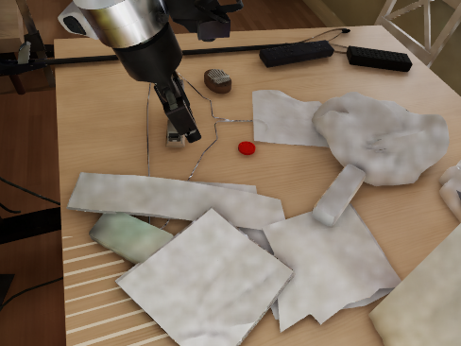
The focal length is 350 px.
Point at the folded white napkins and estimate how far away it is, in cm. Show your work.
Position in the image: (195, 284)
Opposite edges: (162, 328), (250, 238)
Span in pixels = √((250 − 162)² + (328 − 238)²) = 126 px
True span ≈ 16.2 cm
Distance = focal length × true span ÷ span in pixels = 350 × 16.2 ÷ 126 = 45.0 cm
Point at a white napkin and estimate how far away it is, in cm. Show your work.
Position in the image: (357, 271)
Opposite edges: (304, 213), (341, 309)
Span in pixels = √((341 − 304)² + (309 − 213)²) = 103 px
True span ≈ 15.7 cm
Distance = focal length × true span ÷ span in pixels = 350 × 15.7 ÷ 103 = 53.3 cm
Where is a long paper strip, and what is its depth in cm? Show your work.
Position in the image: (97, 192)
Opposite edges: (73, 188), (283, 210)
Span in pixels = √((283 − 73)² + (210 − 188)²) = 211 px
True span ≈ 31.3 cm
Distance = focal length × true span ÷ span in pixels = 350 × 31.3 ÷ 211 = 51.9 cm
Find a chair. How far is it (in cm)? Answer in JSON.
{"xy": [384, 18], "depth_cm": 162.0}
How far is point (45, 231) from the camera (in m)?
1.15
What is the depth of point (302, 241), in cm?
51.5
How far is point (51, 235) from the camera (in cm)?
128.3
